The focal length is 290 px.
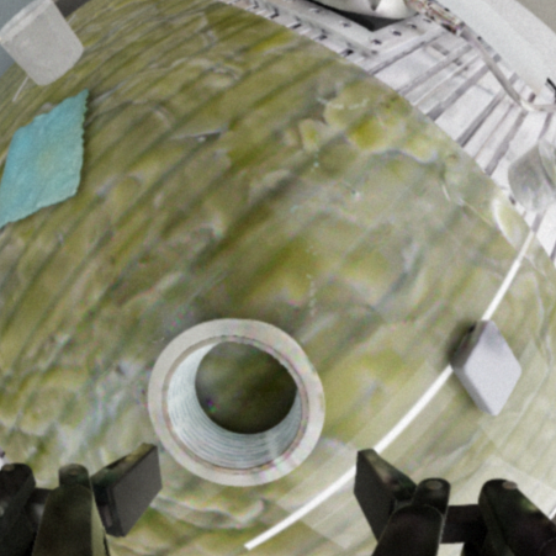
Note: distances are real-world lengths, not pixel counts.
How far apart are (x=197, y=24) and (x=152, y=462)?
0.44 metres

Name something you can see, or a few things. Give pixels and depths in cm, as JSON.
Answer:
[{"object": "clear cup", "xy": [555, 170], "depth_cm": 14.9}, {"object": "translucent cup", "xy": [47, 62], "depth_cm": 21.7}, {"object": "small grey box", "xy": [493, 372], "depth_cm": 17.0}, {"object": "blue cloth", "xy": [33, 178], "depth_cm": 22.1}]

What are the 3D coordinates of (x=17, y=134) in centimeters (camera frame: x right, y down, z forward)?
(-34.0, -19.0, 23.1)

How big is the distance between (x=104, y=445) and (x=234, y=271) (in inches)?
7.59

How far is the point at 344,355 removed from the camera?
0.649 ft

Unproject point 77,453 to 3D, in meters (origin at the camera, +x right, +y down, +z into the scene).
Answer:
(-0.187, 0.162, 0.185)

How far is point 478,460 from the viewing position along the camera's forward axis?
17.9 centimetres

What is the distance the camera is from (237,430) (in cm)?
19.0

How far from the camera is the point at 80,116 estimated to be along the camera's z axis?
9.02 inches

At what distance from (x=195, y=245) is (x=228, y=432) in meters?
0.14

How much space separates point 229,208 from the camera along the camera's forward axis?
216mm

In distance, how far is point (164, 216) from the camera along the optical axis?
21.6 cm

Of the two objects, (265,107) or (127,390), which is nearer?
(127,390)

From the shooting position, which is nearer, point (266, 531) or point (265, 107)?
point (266, 531)

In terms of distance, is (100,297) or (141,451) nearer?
(141,451)

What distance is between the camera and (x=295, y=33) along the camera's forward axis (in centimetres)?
25.1

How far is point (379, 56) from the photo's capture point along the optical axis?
0.23 metres

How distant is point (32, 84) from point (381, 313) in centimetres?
58.1
